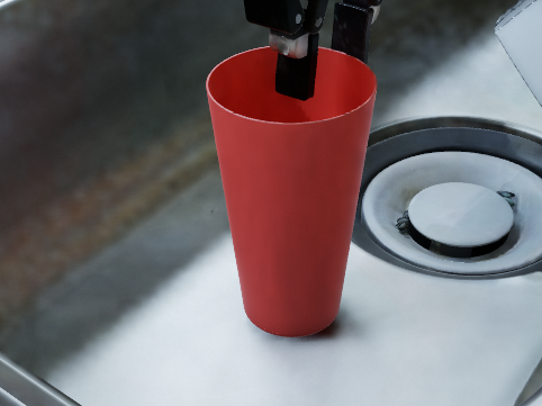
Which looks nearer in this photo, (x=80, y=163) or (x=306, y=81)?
(x=306, y=81)

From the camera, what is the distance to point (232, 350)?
0.54 metres

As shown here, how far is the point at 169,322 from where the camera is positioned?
0.56m

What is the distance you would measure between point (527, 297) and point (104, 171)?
287mm

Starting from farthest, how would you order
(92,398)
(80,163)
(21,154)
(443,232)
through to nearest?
(443,232), (80,163), (21,154), (92,398)

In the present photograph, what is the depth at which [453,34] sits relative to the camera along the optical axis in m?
0.84

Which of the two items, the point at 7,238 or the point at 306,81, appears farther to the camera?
the point at 7,238

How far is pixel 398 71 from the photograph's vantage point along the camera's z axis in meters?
0.79

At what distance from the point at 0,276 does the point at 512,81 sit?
0.44 m

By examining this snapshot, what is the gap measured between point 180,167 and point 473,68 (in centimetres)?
28.1

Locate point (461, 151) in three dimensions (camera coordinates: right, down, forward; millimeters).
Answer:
(149, -41, 735)

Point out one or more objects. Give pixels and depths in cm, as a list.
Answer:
- red cup (305, 163): 46.3 cm

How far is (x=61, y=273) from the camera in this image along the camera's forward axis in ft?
1.96

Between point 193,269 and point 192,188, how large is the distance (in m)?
0.08

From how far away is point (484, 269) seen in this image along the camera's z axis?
2.043ft

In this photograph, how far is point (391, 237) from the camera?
65.3 centimetres

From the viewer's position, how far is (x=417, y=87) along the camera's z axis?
774 millimetres

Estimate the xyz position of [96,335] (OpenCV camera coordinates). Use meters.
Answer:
(-0.104, 0.079, 0.557)
